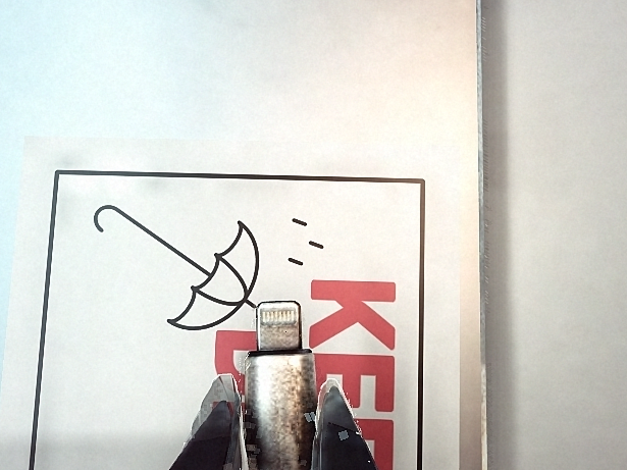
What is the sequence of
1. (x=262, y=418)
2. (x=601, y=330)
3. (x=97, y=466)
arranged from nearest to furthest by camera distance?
(x=262, y=418) → (x=97, y=466) → (x=601, y=330)

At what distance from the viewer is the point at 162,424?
0.147 m

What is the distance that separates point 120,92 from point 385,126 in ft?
0.183

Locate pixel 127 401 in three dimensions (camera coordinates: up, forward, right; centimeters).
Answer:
(-3.3, 14.7, -3.6)

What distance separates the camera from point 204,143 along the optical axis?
6.04 inches

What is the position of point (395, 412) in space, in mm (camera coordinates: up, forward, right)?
(-34, 145, 16)

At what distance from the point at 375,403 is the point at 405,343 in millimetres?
13

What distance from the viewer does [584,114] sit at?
17.3cm

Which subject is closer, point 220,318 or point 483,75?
point 220,318

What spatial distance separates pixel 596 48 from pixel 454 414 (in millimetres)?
94

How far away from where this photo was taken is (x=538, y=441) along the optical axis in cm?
16.4

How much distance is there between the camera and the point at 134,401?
147mm

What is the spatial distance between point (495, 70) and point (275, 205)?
65 mm

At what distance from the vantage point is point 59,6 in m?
0.159

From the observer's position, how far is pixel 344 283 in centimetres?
14.8

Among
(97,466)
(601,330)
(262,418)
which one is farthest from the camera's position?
(601,330)

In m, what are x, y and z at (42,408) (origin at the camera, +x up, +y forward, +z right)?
(-0.034, 0.148, -0.053)

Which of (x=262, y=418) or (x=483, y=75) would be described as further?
(x=483, y=75)

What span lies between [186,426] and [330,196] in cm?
5.4

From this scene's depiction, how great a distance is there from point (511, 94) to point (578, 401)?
72mm

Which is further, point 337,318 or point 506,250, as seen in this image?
point 506,250

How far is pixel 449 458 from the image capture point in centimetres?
14.3

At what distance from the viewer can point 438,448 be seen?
144 mm
